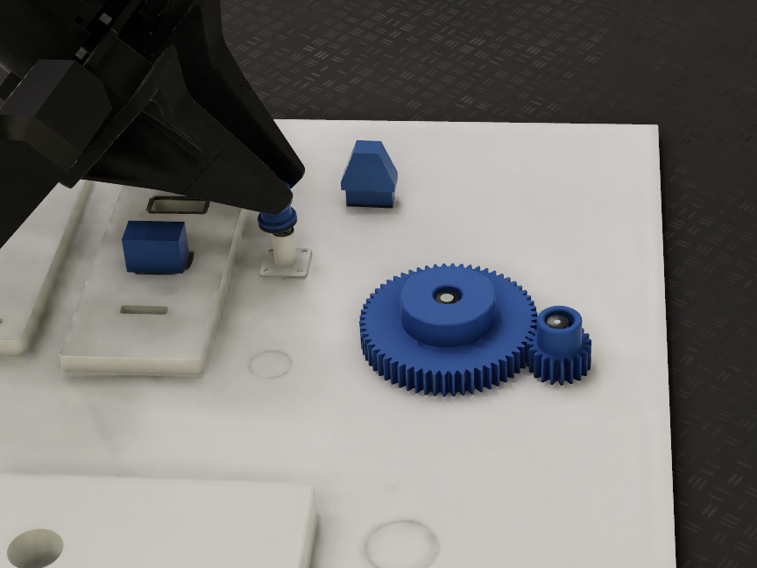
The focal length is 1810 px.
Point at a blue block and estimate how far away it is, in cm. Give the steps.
Pixel: (371, 173)
Opposite edges: (343, 172), (397, 175)
Size in the image = √((397 − 343)² + (175 − 172)²) = 54 px
Actual size ≈ 2.1 cm
Distance = focal length × actual size ÷ size in the image = 1810 × 2.1 ÷ 54 = 70.4 cm
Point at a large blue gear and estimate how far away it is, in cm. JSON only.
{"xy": [452, 362], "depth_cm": 61.5}
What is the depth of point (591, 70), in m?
0.80
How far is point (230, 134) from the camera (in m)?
0.64
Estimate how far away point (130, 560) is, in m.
0.54
